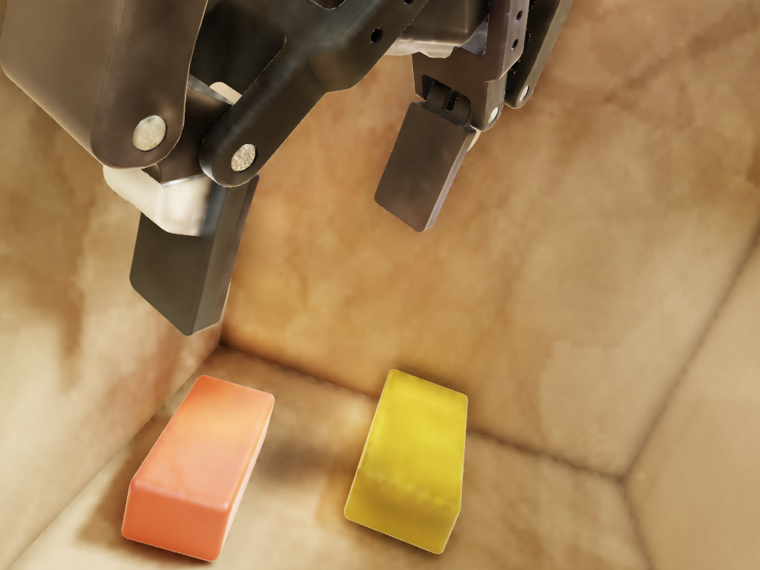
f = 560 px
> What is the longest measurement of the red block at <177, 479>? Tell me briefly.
Roughly 0.055 m at its longest.
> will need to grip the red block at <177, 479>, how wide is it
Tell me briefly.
Just about 0.031 m.
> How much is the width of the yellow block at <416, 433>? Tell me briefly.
0.035 m or so.
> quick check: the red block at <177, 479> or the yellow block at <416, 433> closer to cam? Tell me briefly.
The red block is closer to the camera.
